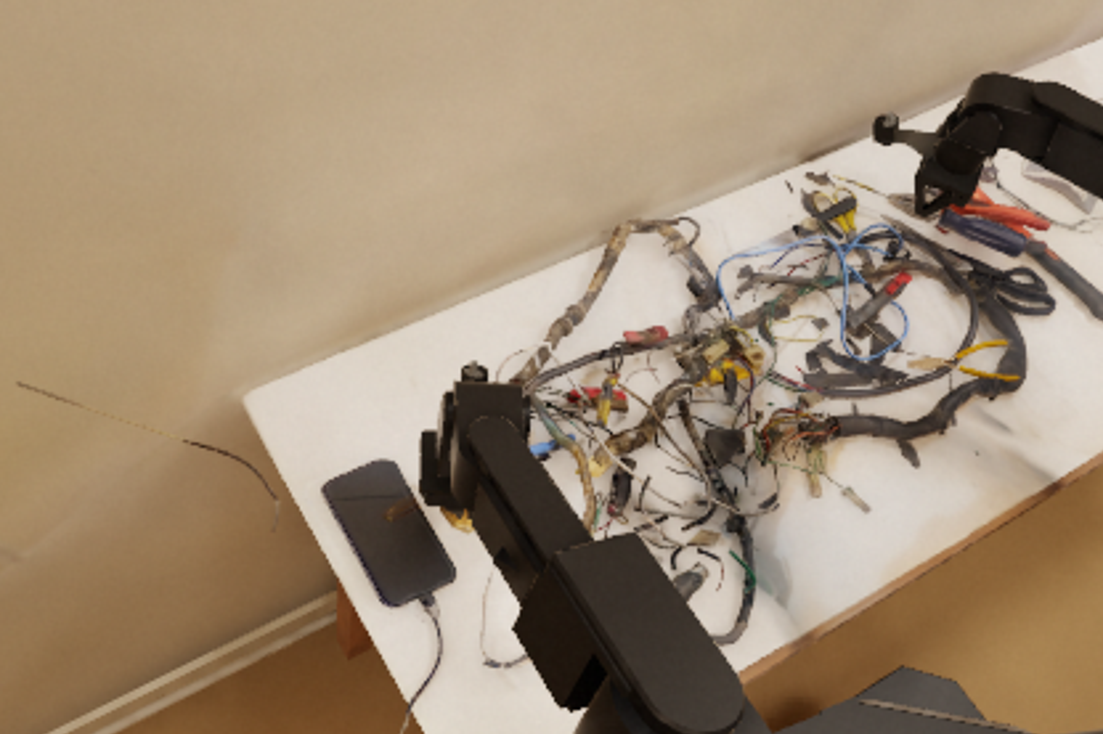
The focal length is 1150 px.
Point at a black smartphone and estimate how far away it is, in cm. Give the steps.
Location: (417, 552)
Edge pixels: (354, 469), (424, 596)
Size in pixels = sqrt((424 - 354)^2 + (596 - 469)^2) = 145 px
Actual size: about 15.7 cm
Distance = focal length * actual size / size in pixels = 1150 * 15.7 / 145 = 124.5 cm
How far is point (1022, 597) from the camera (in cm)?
215.8
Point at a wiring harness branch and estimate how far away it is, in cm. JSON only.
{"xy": [682, 247], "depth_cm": 139.7}
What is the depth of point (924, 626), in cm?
210.2
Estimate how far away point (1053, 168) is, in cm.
128.3
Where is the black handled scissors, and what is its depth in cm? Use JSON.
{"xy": [987, 274], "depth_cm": 146.0}
